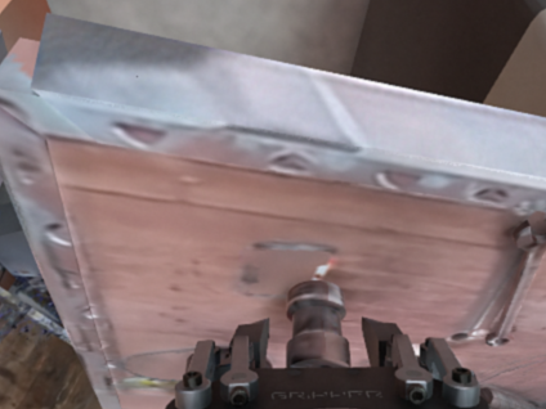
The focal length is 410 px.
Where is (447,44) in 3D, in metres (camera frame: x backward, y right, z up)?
(-0.511, 0.223, 0.190)

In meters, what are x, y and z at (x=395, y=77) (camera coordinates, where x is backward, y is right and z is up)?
(-0.697, 0.217, 0.202)

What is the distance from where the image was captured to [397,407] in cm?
10.6

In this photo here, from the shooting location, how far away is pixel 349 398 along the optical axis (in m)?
0.113

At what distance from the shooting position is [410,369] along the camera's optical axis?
116 millimetres

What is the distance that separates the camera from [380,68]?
795 millimetres

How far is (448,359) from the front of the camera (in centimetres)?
12.2

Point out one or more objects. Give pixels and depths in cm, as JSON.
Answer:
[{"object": "combination wrench", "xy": [528, 270], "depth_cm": 19.1}]

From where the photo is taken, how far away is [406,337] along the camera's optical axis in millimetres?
144

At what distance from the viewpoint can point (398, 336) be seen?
14.5 centimetres

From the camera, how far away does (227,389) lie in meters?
0.113
